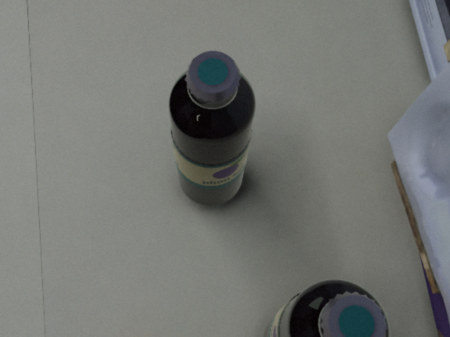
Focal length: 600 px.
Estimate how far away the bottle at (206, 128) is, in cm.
35.6
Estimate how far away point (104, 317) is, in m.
0.45
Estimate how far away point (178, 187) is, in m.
0.48
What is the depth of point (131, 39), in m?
0.53
